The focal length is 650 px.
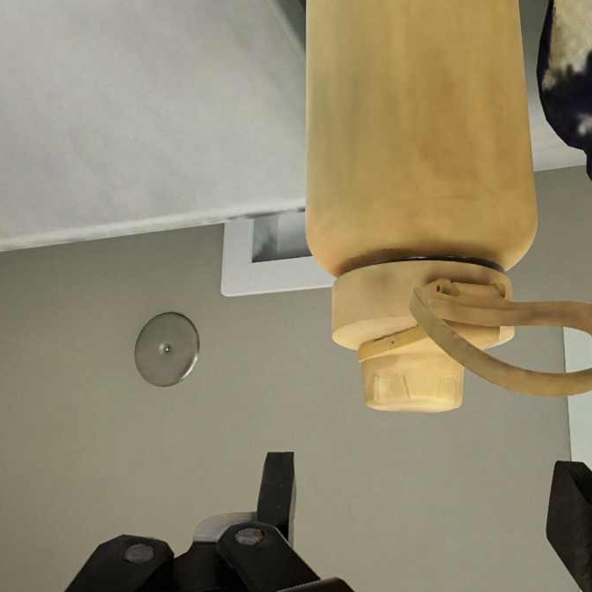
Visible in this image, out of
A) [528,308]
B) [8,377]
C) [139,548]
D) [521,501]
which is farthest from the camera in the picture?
[8,377]

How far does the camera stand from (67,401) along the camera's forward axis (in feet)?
3.120

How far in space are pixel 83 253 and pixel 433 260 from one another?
2.879 feet

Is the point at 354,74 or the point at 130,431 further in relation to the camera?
the point at 130,431

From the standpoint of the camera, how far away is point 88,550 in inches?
34.22

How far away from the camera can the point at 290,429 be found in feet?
2.609

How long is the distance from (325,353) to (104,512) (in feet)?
1.232

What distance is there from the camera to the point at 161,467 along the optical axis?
857 mm

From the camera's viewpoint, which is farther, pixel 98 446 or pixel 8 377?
pixel 8 377

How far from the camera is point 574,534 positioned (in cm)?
14.2

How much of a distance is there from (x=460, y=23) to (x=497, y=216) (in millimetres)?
72

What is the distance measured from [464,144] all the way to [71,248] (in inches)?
35.60

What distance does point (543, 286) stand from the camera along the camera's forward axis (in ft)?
2.350

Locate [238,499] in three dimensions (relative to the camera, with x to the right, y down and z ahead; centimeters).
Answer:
(-7.0, 25.3, 79.9)

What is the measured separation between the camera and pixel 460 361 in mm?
163

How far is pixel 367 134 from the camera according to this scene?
22.9 centimetres

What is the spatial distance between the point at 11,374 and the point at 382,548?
632 mm

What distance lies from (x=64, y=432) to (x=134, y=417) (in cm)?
12.2

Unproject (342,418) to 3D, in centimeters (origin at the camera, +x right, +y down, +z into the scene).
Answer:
(5.6, 14.8, 77.1)

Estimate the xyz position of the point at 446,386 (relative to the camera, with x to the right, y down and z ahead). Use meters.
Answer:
(0.056, 0.034, 0.237)

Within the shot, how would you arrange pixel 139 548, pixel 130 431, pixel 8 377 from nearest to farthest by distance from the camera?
pixel 139 548, pixel 130 431, pixel 8 377

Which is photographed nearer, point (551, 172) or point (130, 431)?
point (551, 172)

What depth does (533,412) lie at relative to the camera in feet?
2.246
